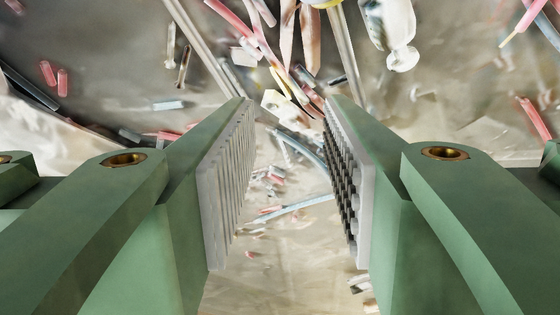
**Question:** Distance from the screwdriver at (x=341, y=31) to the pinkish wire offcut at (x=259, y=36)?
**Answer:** Roughly 1.3 inches in a straight line.

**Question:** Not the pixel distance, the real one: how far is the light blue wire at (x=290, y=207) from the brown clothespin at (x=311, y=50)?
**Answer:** I'd say 5.1 inches.

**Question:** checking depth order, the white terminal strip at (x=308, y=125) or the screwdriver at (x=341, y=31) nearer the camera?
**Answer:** It looks like the screwdriver is nearer.

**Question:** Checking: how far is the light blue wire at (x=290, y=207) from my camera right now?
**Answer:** Around 9.3 inches.

